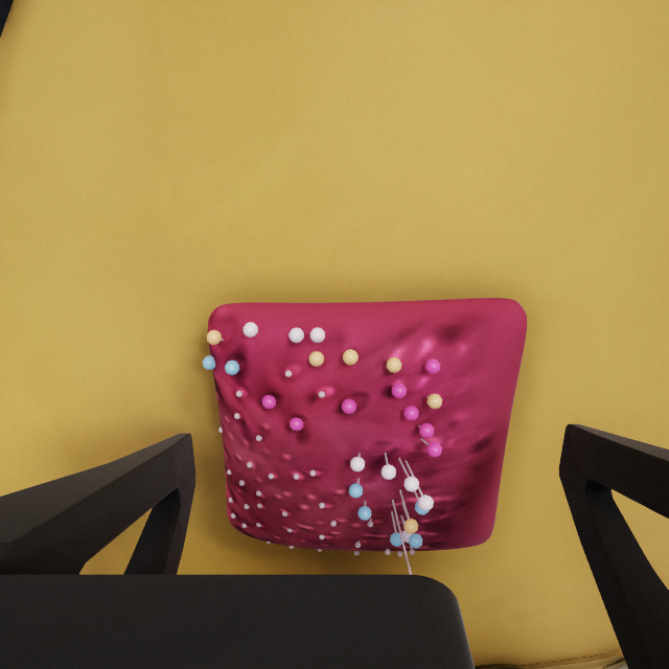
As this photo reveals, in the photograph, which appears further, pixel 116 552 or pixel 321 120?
pixel 116 552

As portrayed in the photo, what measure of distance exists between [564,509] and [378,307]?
0.122 meters

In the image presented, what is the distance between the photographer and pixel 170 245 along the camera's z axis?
6.37 inches

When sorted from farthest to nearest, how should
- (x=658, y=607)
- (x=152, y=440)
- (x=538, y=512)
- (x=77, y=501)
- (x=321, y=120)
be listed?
(x=538, y=512)
(x=152, y=440)
(x=321, y=120)
(x=658, y=607)
(x=77, y=501)

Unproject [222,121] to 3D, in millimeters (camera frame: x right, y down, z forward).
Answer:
(-27, -51, 144)

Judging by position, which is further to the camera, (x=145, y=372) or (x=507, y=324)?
(x=145, y=372)

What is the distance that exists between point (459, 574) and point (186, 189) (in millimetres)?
183

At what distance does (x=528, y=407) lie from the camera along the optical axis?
194 mm

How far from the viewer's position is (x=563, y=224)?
0.523ft

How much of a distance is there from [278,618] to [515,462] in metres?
0.162

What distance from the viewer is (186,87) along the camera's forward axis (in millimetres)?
140

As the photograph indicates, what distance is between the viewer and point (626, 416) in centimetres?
19.7

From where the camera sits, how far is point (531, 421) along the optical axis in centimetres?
19.8

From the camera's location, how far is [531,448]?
0.671 feet

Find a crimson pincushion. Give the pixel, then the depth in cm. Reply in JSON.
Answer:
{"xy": [394, 447], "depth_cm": 15.4}

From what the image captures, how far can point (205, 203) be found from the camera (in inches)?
6.12

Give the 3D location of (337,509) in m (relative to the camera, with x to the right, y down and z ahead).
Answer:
(0.001, 0.048, 0.165)

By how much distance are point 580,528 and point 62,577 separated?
0.361 feet
